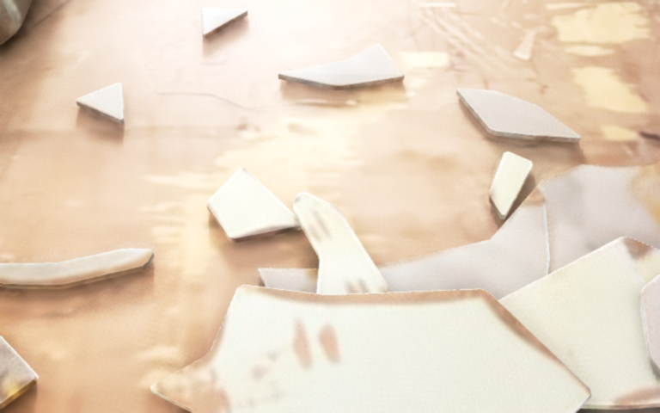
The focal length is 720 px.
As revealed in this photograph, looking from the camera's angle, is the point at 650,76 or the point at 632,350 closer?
the point at 632,350

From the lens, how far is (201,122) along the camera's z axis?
22.7 centimetres

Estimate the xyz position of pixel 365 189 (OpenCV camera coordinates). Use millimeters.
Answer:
(10, -5, 210)

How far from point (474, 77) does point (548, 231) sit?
2.65 inches

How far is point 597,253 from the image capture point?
18.9 cm

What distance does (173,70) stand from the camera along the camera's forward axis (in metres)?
0.243

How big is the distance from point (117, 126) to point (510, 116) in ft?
0.402

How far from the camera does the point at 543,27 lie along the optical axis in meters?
0.257

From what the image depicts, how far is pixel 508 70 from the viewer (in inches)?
9.55

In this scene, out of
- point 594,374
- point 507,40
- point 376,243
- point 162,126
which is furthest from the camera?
point 507,40

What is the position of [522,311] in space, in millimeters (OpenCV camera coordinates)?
(47, 26, 178)

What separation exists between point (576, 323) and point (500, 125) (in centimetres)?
7.1

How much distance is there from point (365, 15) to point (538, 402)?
6.12 inches

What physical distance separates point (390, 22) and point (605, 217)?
0.106 metres

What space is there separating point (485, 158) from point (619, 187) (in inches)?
1.51

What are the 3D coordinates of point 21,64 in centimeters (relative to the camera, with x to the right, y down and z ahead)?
(-10.5, -4.8, 24.6)

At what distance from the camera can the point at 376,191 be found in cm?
20.9

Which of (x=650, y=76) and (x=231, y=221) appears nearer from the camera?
(x=231, y=221)

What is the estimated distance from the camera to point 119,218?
20.3cm

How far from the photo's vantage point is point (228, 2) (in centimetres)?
26.7

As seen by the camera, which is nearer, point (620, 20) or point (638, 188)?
point (638, 188)

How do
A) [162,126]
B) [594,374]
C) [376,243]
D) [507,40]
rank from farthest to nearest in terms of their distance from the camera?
[507,40] → [162,126] → [376,243] → [594,374]

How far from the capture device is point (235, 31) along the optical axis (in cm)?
25.6
